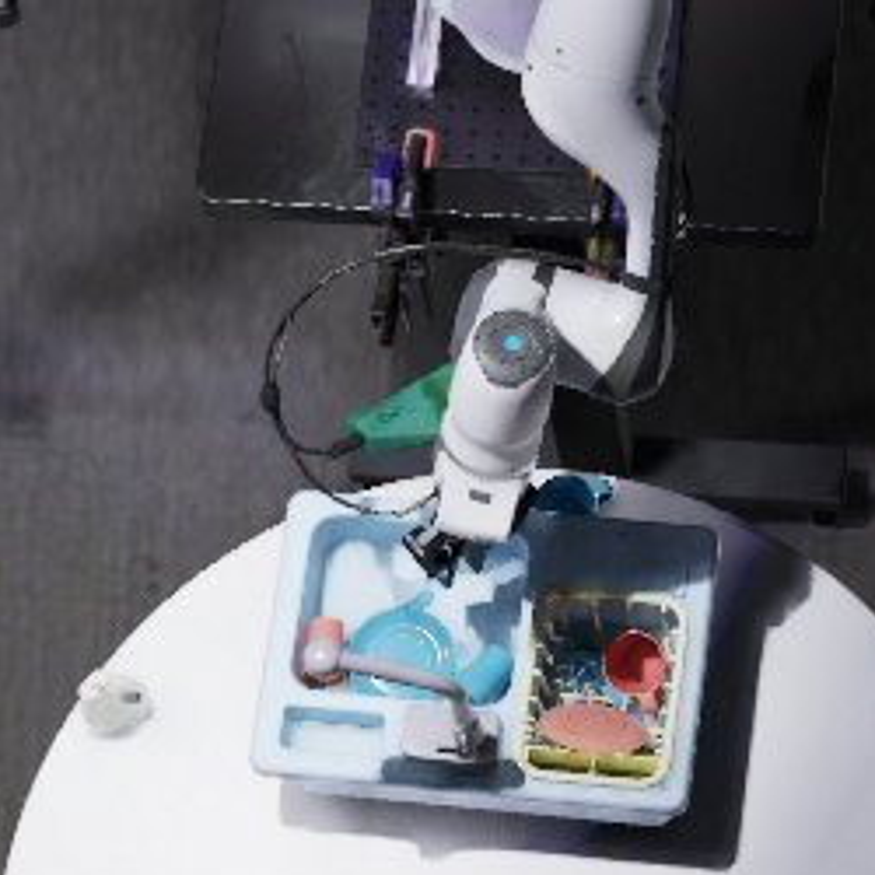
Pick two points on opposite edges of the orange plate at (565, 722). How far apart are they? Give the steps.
Physical span ≈ 9.4 cm
Edge pixels: (542, 729), (646, 729)
Span in the image = 646 − 542 = 104 px
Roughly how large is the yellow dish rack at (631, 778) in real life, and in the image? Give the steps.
Physical span ≈ 18.1 cm
Edge pixels: (588, 786), (613, 592)
Span in the image = √((613 − 588)² + (786 − 592)²) = 196 px
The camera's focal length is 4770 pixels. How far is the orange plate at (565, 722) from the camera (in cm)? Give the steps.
Depth = focal length × physical span ÷ span in the image = 4770 × 9.4 ÷ 104 = 431.1 cm
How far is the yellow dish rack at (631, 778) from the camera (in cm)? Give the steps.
Depth = focal length × physical span ÷ span in the image = 4770 × 18.1 ÷ 196 = 440.5 cm
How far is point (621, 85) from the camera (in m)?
3.907
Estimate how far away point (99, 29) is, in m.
5.820
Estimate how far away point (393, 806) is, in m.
4.295
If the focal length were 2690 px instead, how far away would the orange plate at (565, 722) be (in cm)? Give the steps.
Depth = focal length × physical span ÷ span in the image = 2690 × 9.4 ÷ 104 = 243.1 cm
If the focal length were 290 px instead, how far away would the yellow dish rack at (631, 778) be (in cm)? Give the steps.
Depth = focal length × physical span ÷ span in the image = 290 × 18.1 ÷ 196 = 26.8 cm
